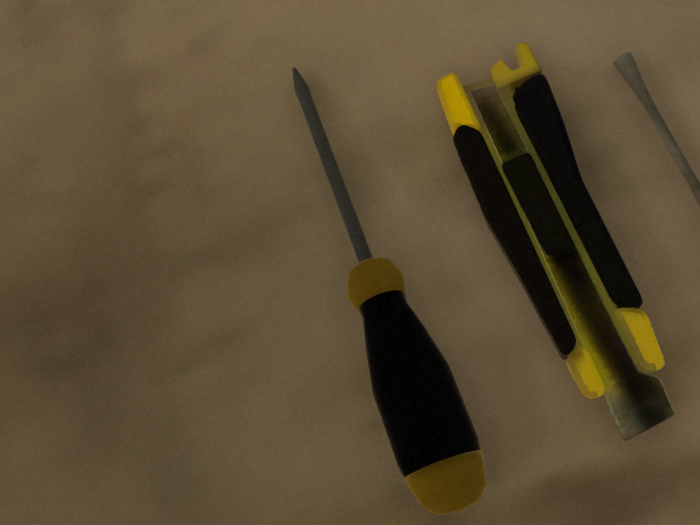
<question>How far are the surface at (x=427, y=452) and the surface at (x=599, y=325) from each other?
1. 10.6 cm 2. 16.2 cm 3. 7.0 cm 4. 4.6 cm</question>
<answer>3. 7.0 cm</answer>
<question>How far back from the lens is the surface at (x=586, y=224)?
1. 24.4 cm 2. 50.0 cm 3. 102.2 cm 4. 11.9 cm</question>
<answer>1. 24.4 cm</answer>
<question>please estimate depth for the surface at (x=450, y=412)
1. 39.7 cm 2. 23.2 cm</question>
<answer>2. 23.2 cm</answer>
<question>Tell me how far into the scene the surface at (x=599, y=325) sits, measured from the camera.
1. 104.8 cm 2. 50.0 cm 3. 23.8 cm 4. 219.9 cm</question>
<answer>3. 23.8 cm</answer>
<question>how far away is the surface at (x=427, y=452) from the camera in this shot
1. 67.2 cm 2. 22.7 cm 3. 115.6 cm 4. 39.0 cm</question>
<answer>2. 22.7 cm</answer>
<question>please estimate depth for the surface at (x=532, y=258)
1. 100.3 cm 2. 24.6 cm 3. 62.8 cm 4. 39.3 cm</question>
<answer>2. 24.6 cm</answer>
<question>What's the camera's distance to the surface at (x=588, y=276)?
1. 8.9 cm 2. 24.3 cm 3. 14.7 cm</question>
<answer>2. 24.3 cm</answer>
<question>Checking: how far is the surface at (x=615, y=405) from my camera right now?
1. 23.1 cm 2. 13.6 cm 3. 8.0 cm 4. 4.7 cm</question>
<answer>1. 23.1 cm</answer>
